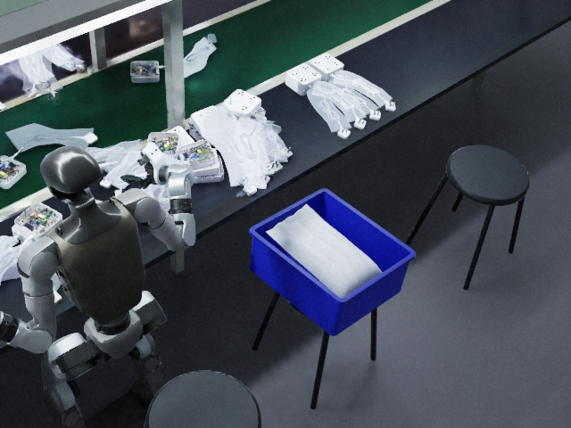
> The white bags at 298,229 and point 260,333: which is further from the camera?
That's point 260,333.
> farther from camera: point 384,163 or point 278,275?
Point 384,163 is the more distant one.
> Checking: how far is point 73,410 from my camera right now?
Its depth is about 2.34 metres.
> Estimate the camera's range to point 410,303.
Around 3.12 metres.
